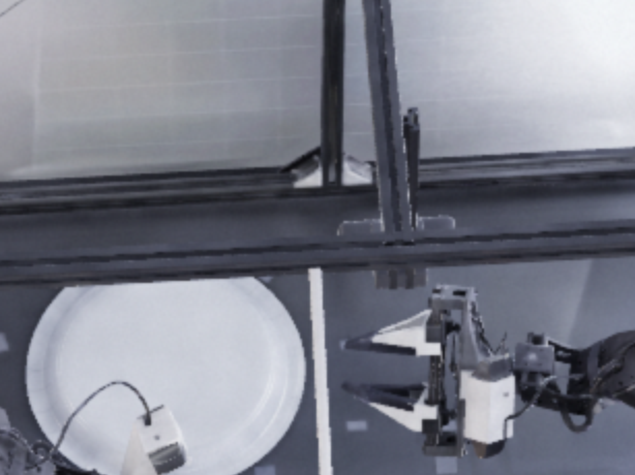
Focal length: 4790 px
Depth to the spot at pixel (218,347), please.

Approximately 14.8 feet.

Estimate the camera's range to the spot at pixel (472,409).

Approximately 13.7 feet.

Is the spot at pixel (143,209) nearer than 33 feet to the camera or not? Return a boolean.

True

Compute the norm of the vector from the spot at pixel (472,409) to the spot at pixel (427,352).

Approximately 0.3 feet.

how far away is the spot at pixel (530,414) from the camera in this shot

Approximately 14.7 feet.

Is the spot at pixel (404,317) more distant from the camera than 30 feet? Return a boolean.

False

The spot at pixel (468,438) — depth?

Approximately 14.1 feet.

What depth does the camera see the spot at pixel (427,352) at?

Approximately 13.9 feet.

